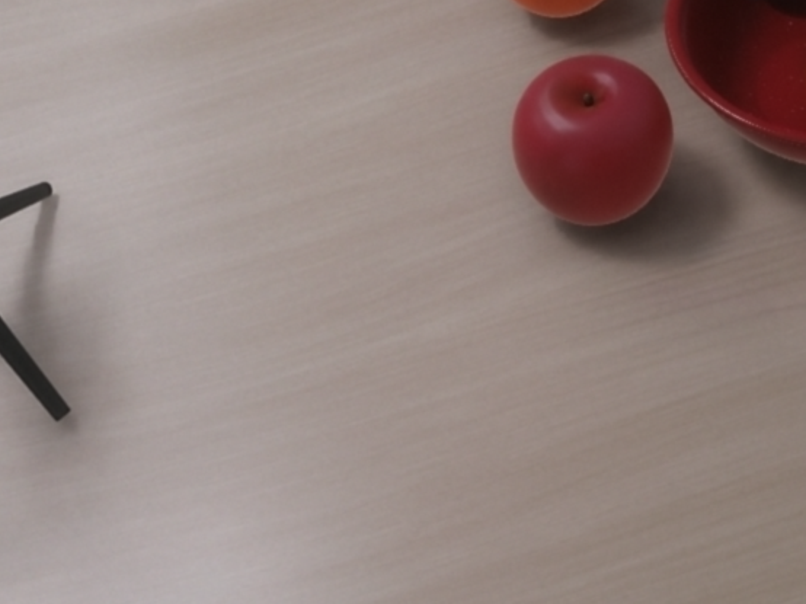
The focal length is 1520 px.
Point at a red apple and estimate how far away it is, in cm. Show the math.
Location: (597, 121)
Endpoints: (592, 53), (592, 225)
Size in the image = 225 - 53 = 172 px
True size ≈ 8.0 cm
Distance = focal length × true size / size in the image = 1520 × 8.0 / 172 = 70.7 cm
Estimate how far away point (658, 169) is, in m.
0.69
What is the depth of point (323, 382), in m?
0.70
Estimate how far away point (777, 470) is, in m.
0.63
